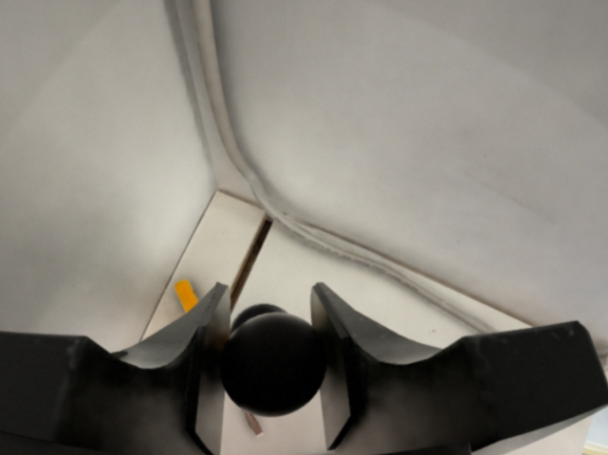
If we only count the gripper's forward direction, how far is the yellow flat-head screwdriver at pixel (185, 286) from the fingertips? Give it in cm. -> Roughly 8 cm ahead of the tips.
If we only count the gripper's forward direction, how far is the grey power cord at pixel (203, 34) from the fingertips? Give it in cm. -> Roughly 8 cm ahead of the tips.
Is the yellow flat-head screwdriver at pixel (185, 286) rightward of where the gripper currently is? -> No.
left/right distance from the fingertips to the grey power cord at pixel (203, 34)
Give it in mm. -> Just about 28 mm to the left.
